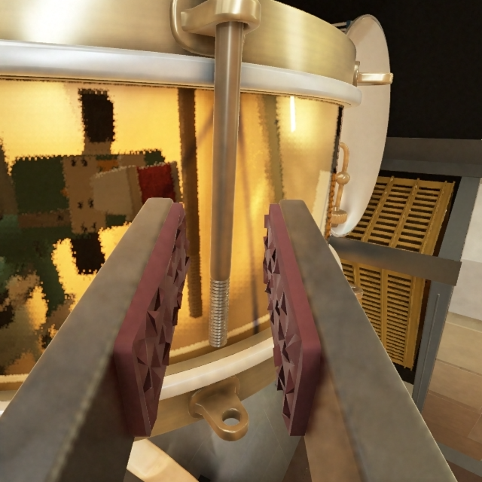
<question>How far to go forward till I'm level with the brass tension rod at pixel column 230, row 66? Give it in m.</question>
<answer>0.025</answer>
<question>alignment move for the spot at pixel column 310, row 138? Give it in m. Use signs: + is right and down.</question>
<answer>0.032, -0.006</answer>
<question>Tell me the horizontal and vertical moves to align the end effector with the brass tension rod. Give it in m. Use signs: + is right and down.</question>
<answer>0.001, -0.033</answer>
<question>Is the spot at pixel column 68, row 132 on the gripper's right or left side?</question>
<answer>left</answer>
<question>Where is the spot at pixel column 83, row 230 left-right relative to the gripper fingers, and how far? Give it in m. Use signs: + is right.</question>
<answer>-0.041</answer>
